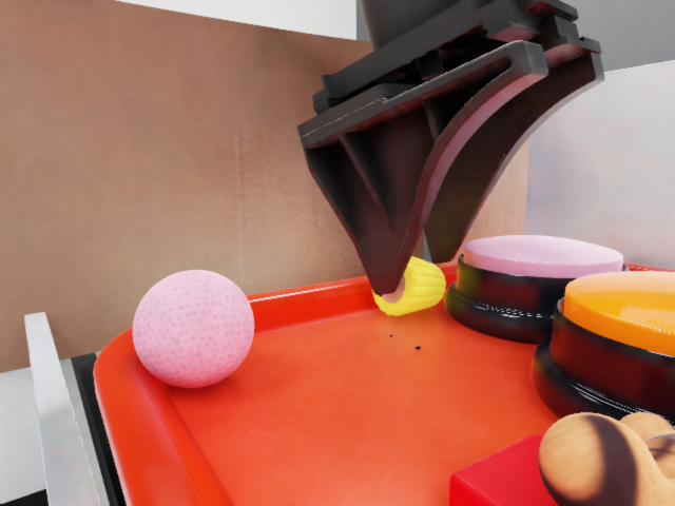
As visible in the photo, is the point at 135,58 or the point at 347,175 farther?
the point at 135,58

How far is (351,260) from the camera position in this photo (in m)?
0.35

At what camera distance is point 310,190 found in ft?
1.07

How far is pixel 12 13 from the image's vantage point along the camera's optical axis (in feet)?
0.71

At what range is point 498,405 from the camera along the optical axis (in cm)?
14.7

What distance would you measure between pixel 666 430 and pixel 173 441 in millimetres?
106

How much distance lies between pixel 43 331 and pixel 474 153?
22.3 centimetres

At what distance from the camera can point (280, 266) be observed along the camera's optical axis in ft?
1.05

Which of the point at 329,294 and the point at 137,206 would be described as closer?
the point at 329,294

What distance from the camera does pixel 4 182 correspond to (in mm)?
225

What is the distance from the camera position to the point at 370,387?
16.0 centimetres

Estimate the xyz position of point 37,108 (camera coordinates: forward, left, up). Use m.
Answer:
(0.228, 0.146, 0.071)

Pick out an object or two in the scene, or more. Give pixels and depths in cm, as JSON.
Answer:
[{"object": "pink ball", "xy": [184, 324], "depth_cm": 14.3}]

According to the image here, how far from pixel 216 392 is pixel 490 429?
0.09 m

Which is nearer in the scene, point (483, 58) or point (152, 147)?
point (483, 58)

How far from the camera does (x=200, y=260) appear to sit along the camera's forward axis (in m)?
0.29

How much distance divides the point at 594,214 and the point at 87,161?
12.16 inches

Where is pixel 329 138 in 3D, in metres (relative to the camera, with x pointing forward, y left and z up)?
(0.196, 0.003, 0.048)
